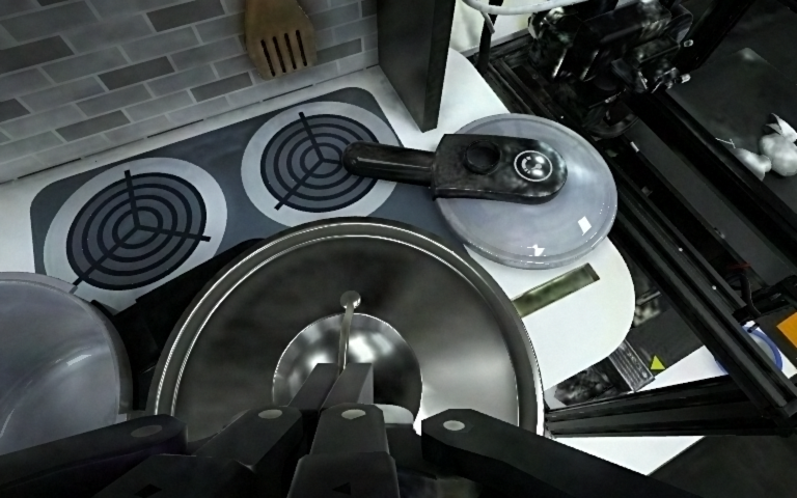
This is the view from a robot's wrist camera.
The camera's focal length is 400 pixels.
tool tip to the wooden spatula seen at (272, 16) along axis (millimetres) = 138
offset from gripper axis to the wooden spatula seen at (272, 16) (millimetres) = left: 66; up: 195
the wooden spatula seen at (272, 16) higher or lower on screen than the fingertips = higher
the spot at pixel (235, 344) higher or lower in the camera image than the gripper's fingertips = higher
